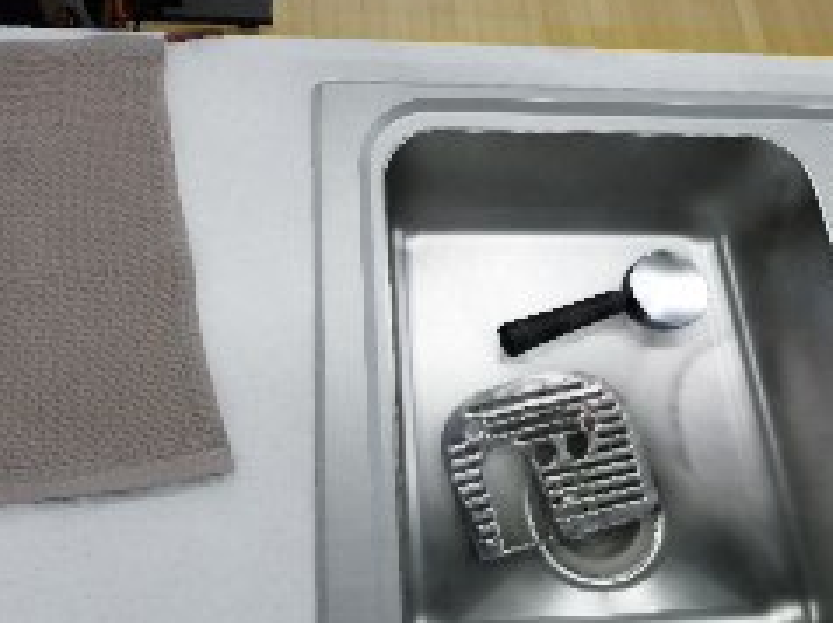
The estimated width of the drip tray grid at 628,418 is 6.8 inches.
The distance between the camera and the drip tray grid at 628,418 comes out to 23.2 inches.
